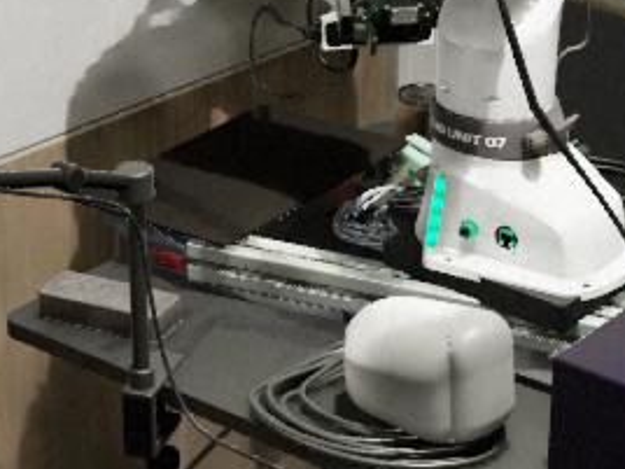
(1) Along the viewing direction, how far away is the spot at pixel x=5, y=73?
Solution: about 2.38 meters
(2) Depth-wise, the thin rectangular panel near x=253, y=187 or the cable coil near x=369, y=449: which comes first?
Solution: the cable coil
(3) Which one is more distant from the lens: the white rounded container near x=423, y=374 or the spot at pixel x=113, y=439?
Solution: the spot at pixel x=113, y=439
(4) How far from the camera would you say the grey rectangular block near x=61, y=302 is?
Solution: about 1.95 meters
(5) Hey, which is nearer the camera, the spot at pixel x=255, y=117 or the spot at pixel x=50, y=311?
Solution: the spot at pixel x=50, y=311
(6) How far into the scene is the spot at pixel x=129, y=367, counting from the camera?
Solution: about 1.84 meters
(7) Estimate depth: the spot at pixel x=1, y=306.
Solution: about 2.50 meters
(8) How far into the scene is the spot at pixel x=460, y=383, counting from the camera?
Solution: about 1.70 meters
